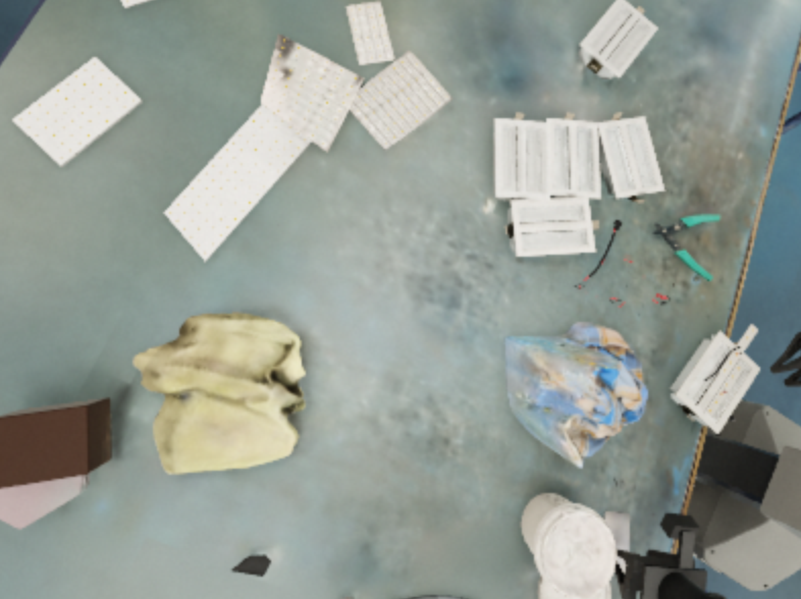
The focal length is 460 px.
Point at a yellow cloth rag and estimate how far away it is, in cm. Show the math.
Position in the image: (217, 416)
Opposite edges: (209, 314), (236, 468)
Span in pixels = sqrt((236 - 209)^2 + (468 - 314)^2) = 156 px
Actual span ≈ 24.6 cm
Distance from the camera = focal length * actual span / span in pixels = 460 * 24.6 / 156 = 72.5 cm
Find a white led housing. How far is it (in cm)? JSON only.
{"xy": [710, 394], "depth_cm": 83.0}
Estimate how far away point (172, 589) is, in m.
0.695
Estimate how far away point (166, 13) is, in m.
0.840
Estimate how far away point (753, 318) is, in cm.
180.1
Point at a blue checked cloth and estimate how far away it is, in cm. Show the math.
Position in the image: (602, 394)
Opposite edges: (511, 407), (641, 381)
Span in pixels = sqrt((641 - 511)^2 + (407 - 381)^2) = 133 px
Actual span ≈ 22.1 cm
Distance from the camera = focal length * actual span / span in pixels = 460 * 22.1 / 133 = 76.4 cm
